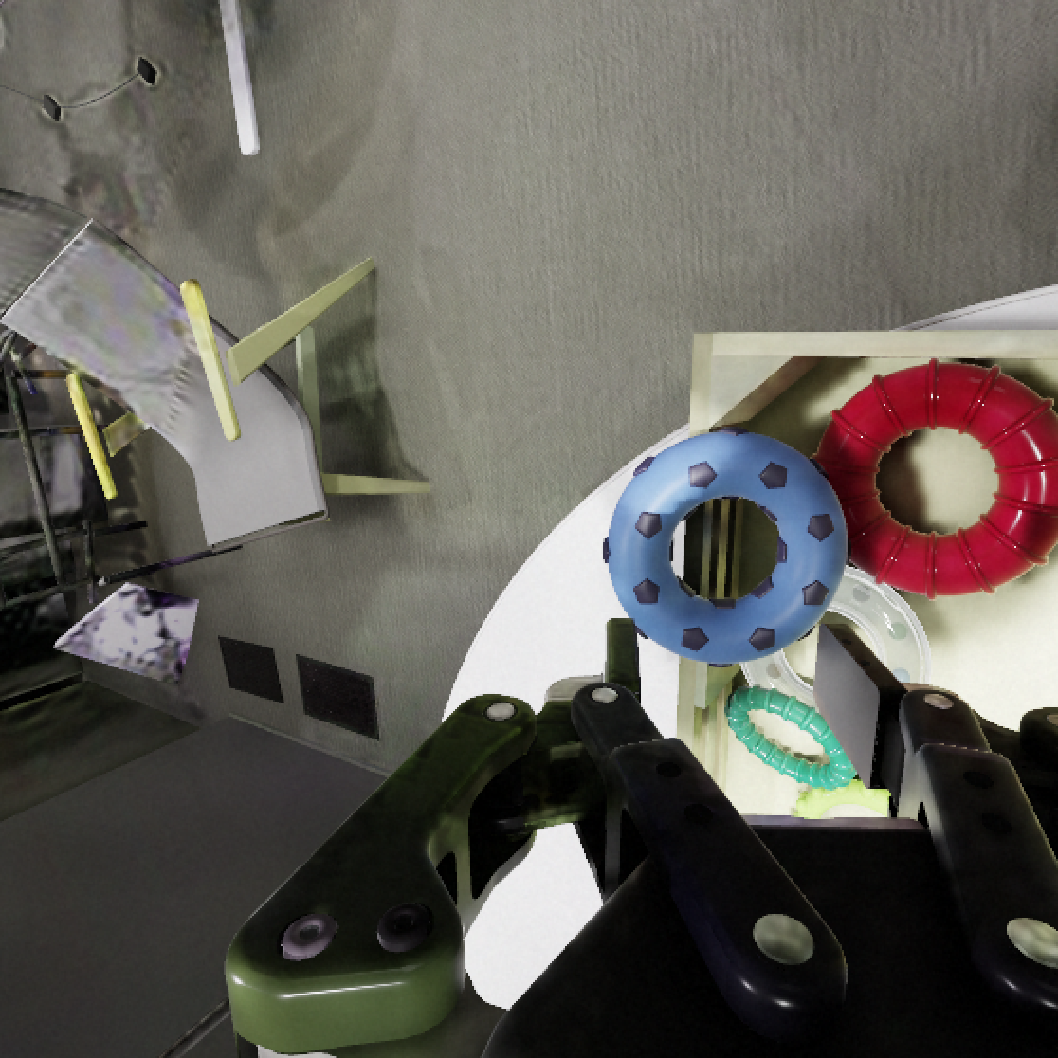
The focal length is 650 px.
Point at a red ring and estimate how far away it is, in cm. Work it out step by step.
Position in the image: (1024, 433)
Endpoints: (911, 366), (997, 587)
Size in the image = √((997 - 911)² + (587 - 366)²) = 237 px
Real size ≈ 8.9 cm
Distance from the camera = focal length · real size / size in the image = 650 · 8.9 / 237 = 24.4 cm
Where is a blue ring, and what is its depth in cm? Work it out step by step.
Position in the image: (670, 611)
Endpoints: (673, 654), (779, 442)
Size in the image = √((779 - 673)² + (654 - 442)²) = 237 px
Real size ≈ 9.3 cm
Distance from the camera = focal length · real size / size in the image = 650 · 9.3 / 237 = 25.5 cm
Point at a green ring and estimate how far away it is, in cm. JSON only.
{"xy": [820, 772], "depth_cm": 30.2}
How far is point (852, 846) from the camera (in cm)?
8.6
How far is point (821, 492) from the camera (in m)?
0.249
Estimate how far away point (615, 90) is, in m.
1.417
